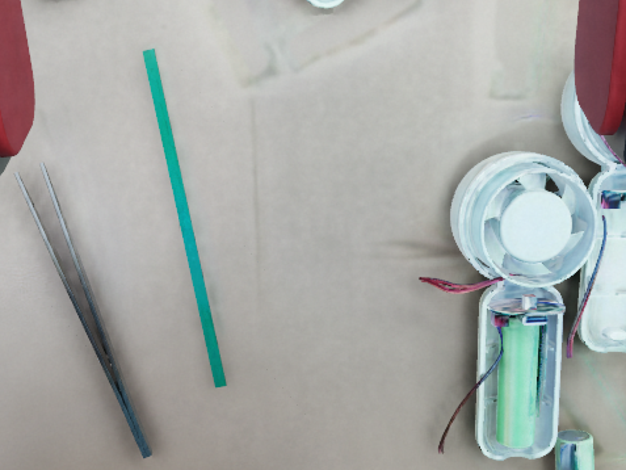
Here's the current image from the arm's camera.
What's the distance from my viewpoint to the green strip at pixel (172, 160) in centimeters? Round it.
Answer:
~32 cm
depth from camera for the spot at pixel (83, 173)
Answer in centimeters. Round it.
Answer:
~32 cm
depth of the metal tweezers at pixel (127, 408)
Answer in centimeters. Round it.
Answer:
~32 cm
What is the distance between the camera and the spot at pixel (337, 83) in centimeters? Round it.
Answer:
~32 cm
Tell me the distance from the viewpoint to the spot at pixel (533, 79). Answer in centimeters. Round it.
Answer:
~33 cm
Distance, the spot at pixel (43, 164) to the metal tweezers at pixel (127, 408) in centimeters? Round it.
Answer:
~9 cm
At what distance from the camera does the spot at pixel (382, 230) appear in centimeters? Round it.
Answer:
~33 cm
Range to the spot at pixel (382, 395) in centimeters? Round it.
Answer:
~34 cm
